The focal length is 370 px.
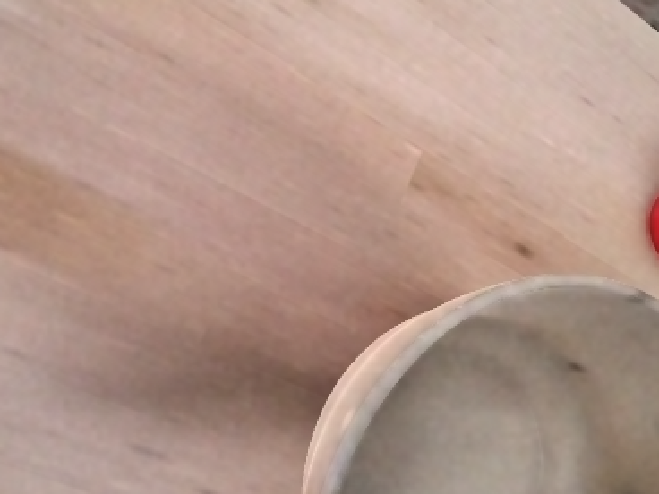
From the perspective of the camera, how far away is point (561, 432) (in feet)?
0.39

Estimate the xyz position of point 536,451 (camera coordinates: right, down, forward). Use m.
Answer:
(0.066, 0.067, 0.120)

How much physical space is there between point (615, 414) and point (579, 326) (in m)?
0.03

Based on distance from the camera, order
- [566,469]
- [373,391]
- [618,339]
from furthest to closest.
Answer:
[566,469], [618,339], [373,391]

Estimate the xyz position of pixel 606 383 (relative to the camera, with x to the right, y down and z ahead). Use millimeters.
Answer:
(79, 40, 108)

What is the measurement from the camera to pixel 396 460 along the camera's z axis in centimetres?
10.6

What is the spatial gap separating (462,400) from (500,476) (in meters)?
0.03

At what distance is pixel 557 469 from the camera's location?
0.12 metres

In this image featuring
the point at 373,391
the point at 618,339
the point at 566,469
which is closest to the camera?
the point at 373,391

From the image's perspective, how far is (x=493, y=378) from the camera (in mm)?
119

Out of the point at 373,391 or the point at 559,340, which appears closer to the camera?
the point at 373,391

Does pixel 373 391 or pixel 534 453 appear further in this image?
pixel 534 453

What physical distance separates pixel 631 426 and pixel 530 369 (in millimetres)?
27

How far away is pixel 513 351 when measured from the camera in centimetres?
11.7

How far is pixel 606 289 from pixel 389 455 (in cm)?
7.1

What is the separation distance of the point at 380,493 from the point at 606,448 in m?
0.07

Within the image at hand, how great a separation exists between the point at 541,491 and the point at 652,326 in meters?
0.07

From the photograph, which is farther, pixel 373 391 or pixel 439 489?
pixel 439 489

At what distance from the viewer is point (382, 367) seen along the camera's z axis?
0.217ft

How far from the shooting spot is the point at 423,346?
0.07 m

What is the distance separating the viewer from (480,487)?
0.11m

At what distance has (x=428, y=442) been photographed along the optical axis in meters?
0.11

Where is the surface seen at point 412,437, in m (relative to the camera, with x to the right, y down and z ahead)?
(0.024, 0.057, 0.109)
